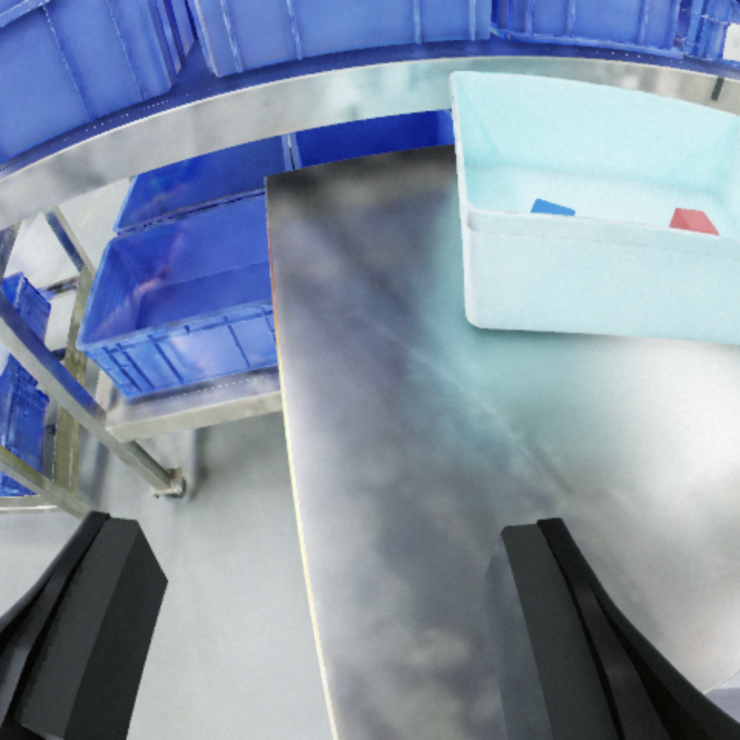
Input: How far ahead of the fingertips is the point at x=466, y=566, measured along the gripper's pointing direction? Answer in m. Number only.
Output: 0.07
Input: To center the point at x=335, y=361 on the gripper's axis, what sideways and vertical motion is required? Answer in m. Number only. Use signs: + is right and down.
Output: (-0.01, 0.08)
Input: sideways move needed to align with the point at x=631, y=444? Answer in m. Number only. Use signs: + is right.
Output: 0.18
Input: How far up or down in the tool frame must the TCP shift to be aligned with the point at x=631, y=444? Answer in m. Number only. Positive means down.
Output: 0.09
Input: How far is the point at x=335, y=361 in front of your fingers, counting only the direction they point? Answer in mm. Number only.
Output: 203
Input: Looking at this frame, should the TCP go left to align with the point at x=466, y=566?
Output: no
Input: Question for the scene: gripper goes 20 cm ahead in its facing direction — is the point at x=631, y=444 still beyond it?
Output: no
